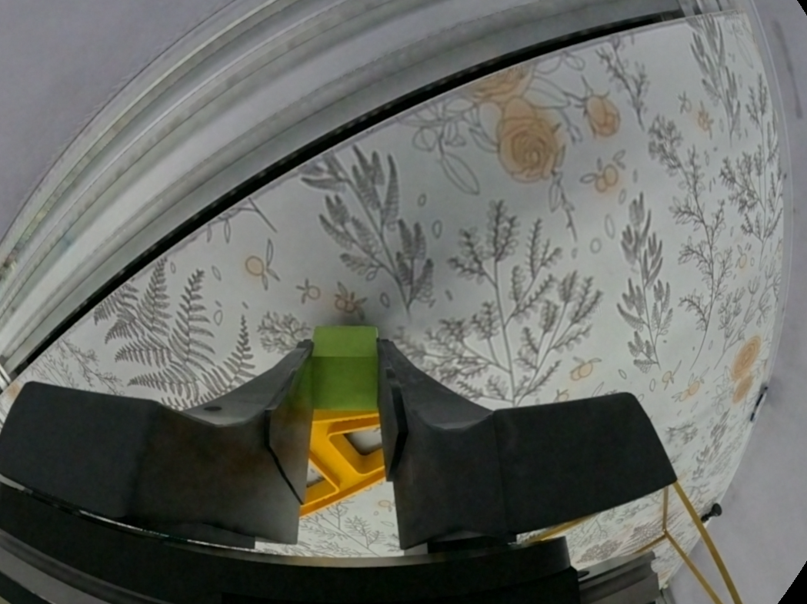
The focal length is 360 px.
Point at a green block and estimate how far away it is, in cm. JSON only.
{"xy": [348, 387], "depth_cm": 13.2}
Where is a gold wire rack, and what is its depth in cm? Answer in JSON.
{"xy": [665, 532], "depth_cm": 24.4}
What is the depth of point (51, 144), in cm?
17.3
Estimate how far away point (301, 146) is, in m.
0.141
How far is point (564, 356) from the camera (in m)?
0.160
